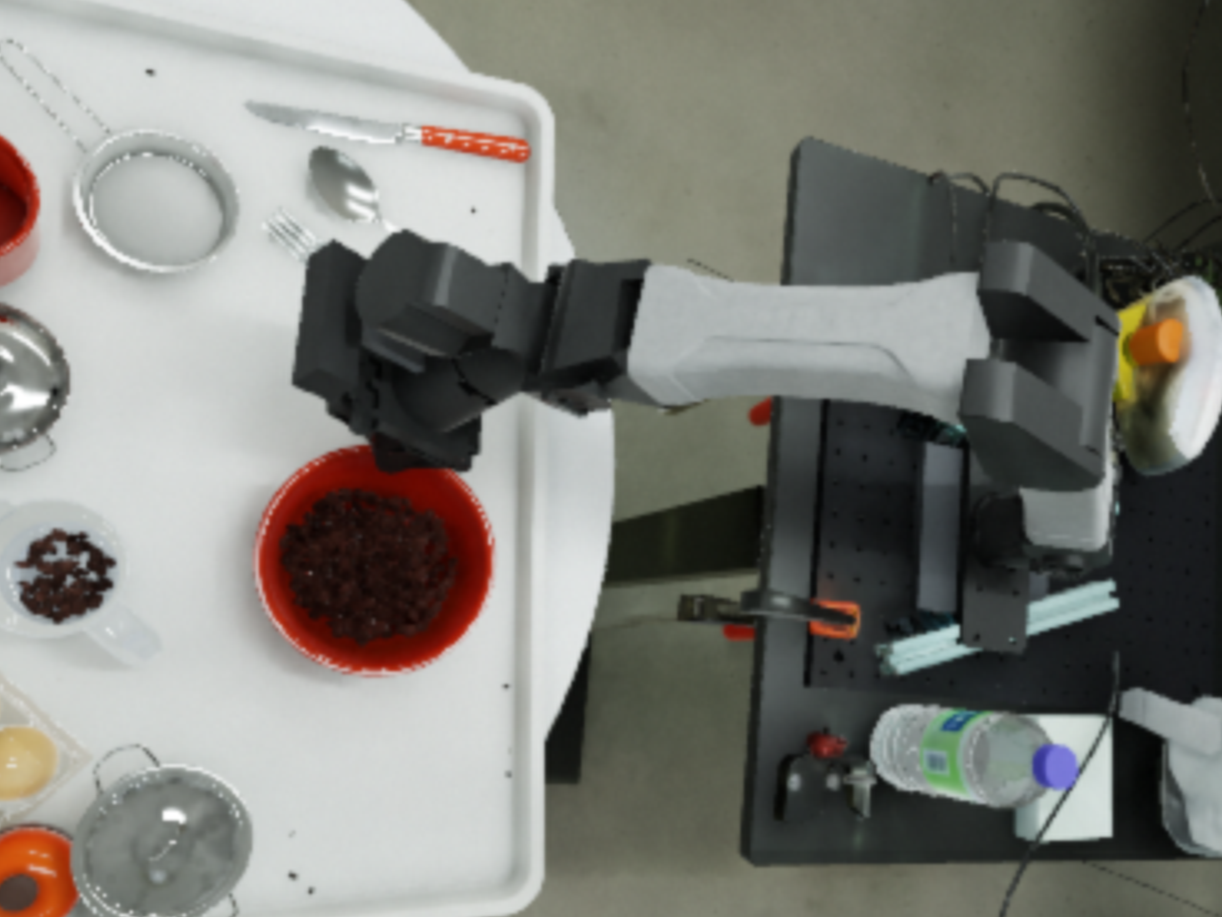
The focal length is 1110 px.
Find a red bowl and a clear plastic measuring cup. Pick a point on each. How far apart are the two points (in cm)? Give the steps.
Red bowl: pixel (443, 486), depth: about 81.4 cm
Clear plastic measuring cup: pixel (4, 523), depth: about 67.5 cm
Offset in the image plane: about 23.0 cm
Depth offset = 81.4 - 67.5 = 13.9 cm
Total distance = sqrt(offset in the image plane^2 + depth offset^2) = sqrt(23.0^2 + 13.9^2) = 26.9 cm
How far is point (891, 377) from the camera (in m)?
0.543
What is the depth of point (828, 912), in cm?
180.5
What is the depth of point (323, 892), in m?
0.793
